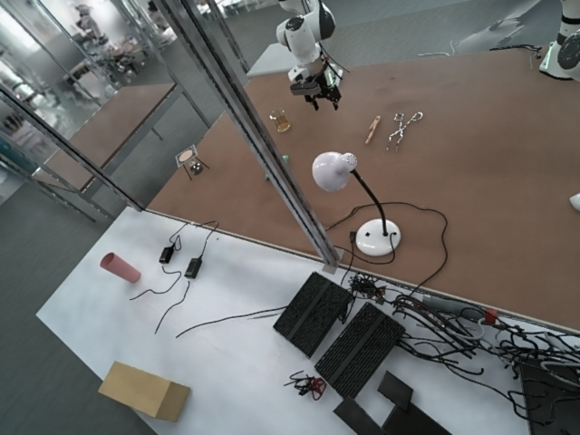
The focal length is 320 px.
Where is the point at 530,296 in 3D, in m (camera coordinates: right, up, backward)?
(0.608, -0.200, -0.816)

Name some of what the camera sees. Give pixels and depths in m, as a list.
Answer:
- white desk lamp [341,168]: 0.878 m
- computer [321,295]: 0.998 m
- cardboard box [165,402]: 0.951 m
- pink tumbler [129,270]: 1.414 m

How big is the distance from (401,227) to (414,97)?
706mm

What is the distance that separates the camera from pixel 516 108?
1186mm

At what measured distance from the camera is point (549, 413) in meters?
0.652

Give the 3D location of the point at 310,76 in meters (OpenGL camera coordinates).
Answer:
(0.075, 0.516, -1.183)

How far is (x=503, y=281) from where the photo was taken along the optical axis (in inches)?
33.93

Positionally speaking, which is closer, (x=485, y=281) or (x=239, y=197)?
(x=485, y=281)

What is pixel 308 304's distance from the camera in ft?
3.298

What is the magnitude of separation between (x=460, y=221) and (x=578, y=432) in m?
0.559

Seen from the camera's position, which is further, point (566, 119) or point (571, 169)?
point (566, 119)

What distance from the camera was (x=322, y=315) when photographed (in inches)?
37.90

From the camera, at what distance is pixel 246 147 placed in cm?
176.2

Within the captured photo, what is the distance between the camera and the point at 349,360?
854 millimetres

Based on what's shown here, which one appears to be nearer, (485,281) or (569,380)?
(569,380)

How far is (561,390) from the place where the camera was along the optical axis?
0.660 m

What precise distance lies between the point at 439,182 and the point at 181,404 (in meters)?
1.119

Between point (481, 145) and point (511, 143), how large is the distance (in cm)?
8.8
